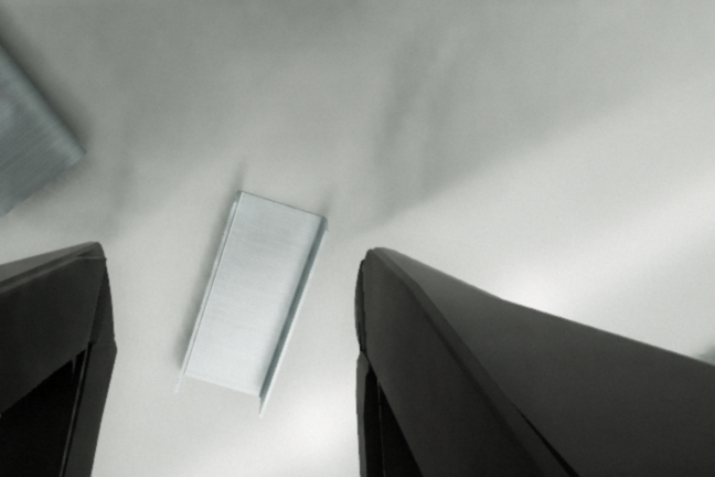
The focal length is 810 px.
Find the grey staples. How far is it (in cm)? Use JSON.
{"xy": [259, 330], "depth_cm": 11.7}
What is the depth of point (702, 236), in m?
0.113
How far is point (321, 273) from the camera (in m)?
0.115
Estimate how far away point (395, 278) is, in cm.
6.1
